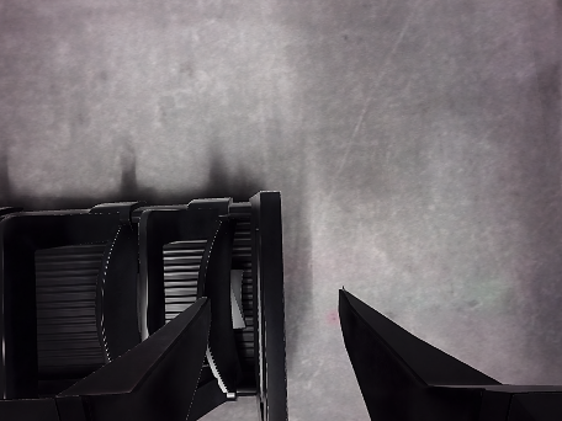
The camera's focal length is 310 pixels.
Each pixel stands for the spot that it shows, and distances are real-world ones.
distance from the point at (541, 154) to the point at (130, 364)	252 millimeters
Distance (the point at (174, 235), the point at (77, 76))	136 millimeters
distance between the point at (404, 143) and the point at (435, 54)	62 millimeters
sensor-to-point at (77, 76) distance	190 millimeters
